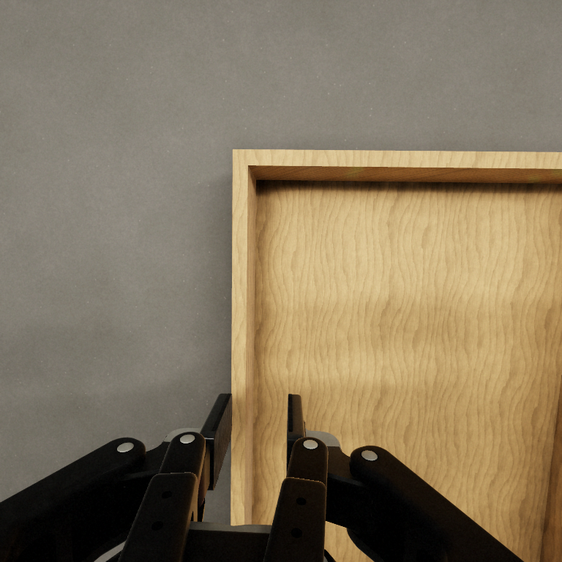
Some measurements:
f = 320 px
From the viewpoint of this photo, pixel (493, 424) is 0.208 m away.
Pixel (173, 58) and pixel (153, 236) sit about 0.110 m from each other.
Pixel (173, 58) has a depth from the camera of 0.197 m.
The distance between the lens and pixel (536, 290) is 0.198 m.
